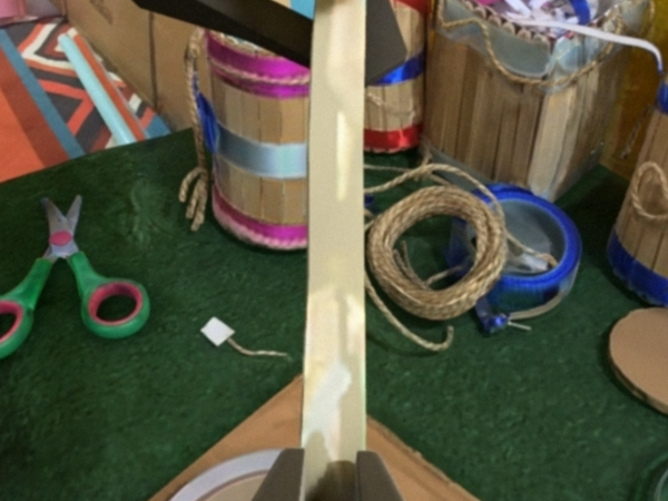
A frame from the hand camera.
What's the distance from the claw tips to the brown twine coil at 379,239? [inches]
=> 10.3 inches
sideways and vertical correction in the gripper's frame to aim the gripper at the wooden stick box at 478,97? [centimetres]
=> Right 7.6 centimetres, down 2.9 centimetres
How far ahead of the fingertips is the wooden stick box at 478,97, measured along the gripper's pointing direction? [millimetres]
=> 300 millimetres
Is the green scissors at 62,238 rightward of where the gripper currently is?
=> No
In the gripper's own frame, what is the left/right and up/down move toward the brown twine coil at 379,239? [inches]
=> Right 0.8 inches, down 3.5 inches
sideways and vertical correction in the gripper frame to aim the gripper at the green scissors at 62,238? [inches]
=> Left 5.9 inches, down 3.9 inches
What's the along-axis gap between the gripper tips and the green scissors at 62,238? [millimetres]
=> 258 millimetres
